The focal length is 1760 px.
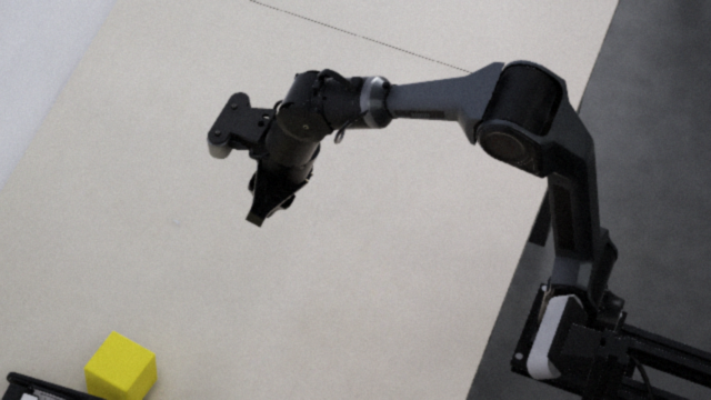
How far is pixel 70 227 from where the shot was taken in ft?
7.31

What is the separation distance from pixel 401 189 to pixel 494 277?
175mm

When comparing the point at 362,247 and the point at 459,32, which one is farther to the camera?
the point at 459,32

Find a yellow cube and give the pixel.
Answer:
(123, 358)

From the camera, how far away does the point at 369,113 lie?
6.147 ft

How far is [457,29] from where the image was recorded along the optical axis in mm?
2448

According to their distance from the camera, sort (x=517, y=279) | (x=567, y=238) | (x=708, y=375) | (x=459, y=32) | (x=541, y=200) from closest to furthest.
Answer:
1. (x=567, y=238)
2. (x=708, y=375)
3. (x=541, y=200)
4. (x=459, y=32)
5. (x=517, y=279)

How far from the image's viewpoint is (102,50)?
2.40 metres

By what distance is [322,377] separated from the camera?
2.12 metres

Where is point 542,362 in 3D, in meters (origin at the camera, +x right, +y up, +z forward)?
(0.170, -0.148, 1.598)

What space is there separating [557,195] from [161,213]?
1.944ft

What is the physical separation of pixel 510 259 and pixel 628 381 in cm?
22.7

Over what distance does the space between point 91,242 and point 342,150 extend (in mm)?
352

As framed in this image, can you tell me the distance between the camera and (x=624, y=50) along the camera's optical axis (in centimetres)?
342.4

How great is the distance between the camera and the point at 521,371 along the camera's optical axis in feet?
7.02

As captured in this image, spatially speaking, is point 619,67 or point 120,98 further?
point 619,67

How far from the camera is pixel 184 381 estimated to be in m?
2.11

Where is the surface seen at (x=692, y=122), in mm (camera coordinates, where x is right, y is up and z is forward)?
(637, 146, 3329)
